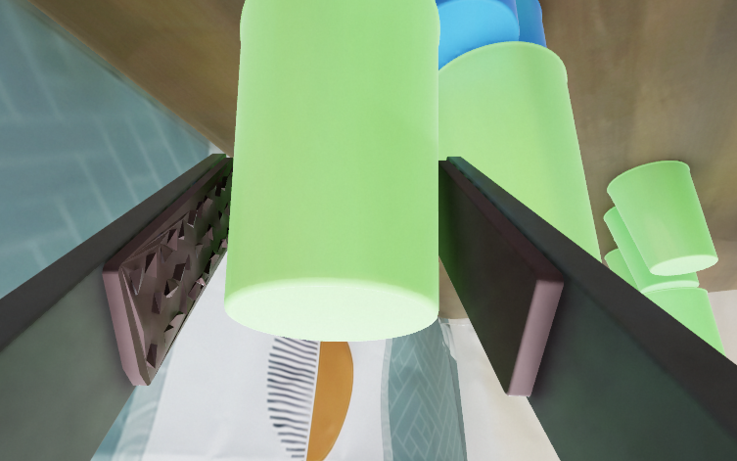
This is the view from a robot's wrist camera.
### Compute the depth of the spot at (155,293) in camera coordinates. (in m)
0.052 m.

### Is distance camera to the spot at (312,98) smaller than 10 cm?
Yes.

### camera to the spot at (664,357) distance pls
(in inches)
1.4 in.

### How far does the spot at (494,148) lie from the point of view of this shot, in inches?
5.2 in.

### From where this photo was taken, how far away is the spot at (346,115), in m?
0.072 m.

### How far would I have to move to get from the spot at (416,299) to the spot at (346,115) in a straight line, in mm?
36 mm.

